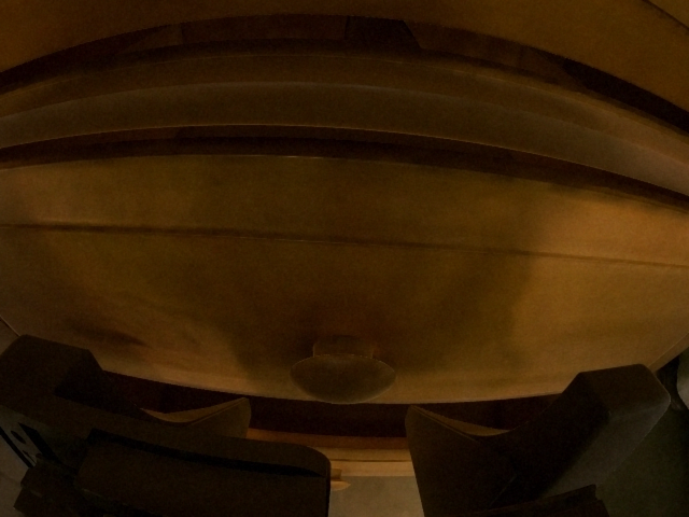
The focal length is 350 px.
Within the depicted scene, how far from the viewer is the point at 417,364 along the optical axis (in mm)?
165

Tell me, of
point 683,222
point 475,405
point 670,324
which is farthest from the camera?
point 475,405

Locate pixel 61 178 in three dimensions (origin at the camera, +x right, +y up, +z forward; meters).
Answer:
(-0.097, 0.028, 0.092)

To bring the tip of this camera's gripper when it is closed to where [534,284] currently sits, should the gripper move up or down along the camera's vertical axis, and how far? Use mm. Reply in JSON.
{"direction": "up", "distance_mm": 59}

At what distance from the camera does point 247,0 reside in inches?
2.48

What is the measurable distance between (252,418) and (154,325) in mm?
314

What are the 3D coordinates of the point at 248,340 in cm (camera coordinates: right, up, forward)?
(-4.3, -3.7, 15.2)

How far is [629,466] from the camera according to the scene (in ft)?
1.573

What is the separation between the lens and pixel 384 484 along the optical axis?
50.2 cm

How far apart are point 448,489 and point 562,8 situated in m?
0.139

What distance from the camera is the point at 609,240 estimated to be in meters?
0.105

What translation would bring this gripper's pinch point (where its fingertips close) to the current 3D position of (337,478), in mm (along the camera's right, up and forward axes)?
(0, -146, 149)

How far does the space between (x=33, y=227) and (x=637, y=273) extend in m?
0.249

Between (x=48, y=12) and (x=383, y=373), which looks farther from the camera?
(x=383, y=373)

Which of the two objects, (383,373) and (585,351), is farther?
(585,351)

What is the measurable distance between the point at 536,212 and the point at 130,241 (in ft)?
0.443

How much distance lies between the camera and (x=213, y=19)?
36.3 cm

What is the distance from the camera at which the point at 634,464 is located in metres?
0.480

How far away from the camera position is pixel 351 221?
0.103 metres

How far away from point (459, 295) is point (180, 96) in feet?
0.356

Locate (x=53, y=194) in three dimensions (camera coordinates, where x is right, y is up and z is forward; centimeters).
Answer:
(-10.5, 2.3, 9.5)

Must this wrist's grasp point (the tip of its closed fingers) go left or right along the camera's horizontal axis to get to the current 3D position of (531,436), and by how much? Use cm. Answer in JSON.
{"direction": "right", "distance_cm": 4.5}

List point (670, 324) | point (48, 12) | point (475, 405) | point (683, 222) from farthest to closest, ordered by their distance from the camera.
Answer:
1. point (475, 405)
2. point (670, 324)
3. point (683, 222)
4. point (48, 12)

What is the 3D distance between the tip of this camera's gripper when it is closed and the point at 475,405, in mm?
366

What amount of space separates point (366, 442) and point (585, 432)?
23.7 cm

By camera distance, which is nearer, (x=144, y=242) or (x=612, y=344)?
(x=144, y=242)

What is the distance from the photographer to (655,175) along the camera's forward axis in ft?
0.245
